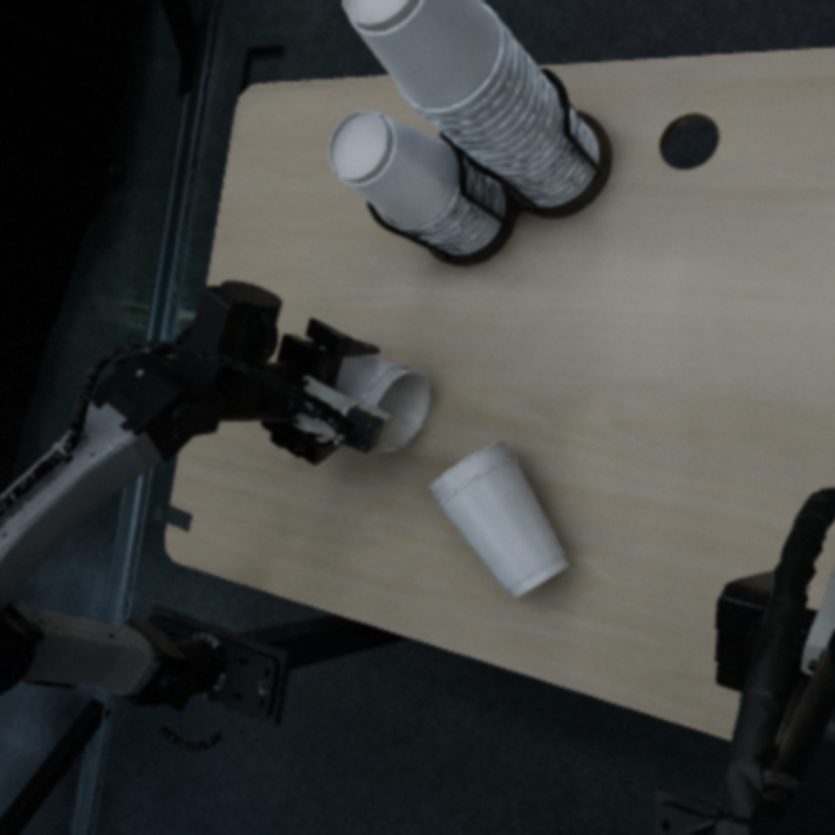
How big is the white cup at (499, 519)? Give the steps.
Physical size: about 11.0 cm
Opposite edges: (475, 478), (538, 584)
Size in pixels = sqrt((538 - 475)^2 + (584 - 478)^2) = 123 px
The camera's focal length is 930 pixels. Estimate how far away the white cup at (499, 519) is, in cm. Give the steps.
Depth = focal length * physical size / size in pixels = 930 * 11.0 / 123 = 83.2 cm
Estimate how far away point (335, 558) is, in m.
1.02
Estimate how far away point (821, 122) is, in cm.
78.9
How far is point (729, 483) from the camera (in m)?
0.81
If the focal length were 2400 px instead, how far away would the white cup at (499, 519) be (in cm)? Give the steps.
Depth = focal length * physical size / size in pixels = 2400 * 11.0 / 123 = 214.6 cm
